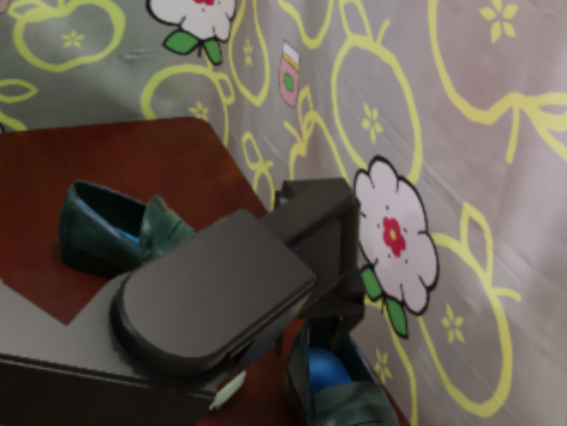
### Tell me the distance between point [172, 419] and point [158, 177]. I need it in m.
~0.9 metres

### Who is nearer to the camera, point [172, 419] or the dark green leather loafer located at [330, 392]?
point [172, 419]

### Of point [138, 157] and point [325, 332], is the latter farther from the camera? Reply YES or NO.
NO

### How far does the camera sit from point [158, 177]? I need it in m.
~1.5 metres

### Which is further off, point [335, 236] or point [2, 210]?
point [2, 210]

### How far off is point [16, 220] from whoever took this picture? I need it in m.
~1.3 metres

